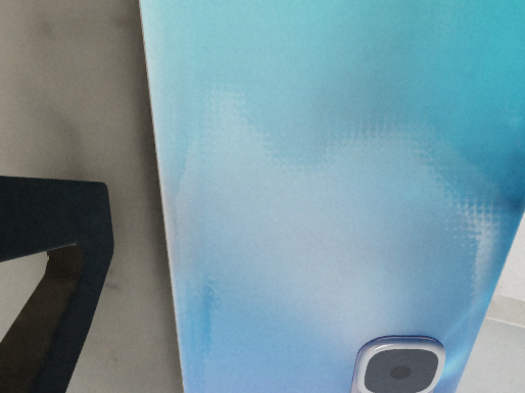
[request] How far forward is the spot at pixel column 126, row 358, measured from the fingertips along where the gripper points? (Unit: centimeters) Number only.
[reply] 2
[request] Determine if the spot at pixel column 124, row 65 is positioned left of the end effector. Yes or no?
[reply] yes
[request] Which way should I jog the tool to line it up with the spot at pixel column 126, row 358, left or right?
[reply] left
